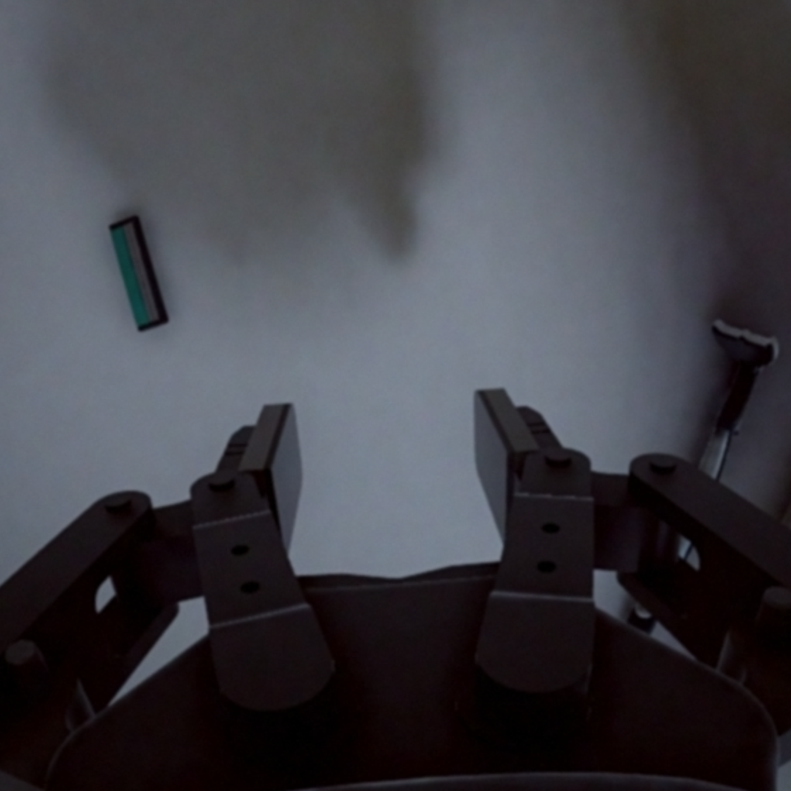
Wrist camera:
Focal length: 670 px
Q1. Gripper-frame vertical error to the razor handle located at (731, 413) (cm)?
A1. down 1.3 cm

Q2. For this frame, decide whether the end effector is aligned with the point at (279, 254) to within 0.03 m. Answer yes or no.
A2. no

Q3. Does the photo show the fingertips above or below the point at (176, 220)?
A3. below

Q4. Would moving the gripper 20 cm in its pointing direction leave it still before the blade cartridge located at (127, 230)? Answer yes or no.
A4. no

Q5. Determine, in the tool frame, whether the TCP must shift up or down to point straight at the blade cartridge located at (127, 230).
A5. up

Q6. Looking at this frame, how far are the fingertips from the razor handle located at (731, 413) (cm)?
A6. roughly 12.9 cm

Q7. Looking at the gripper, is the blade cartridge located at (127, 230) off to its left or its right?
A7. left

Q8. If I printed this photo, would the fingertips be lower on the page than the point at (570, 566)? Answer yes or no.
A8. no

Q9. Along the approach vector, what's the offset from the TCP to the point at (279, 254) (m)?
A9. roughly 0.074 m

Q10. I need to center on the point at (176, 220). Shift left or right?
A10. left

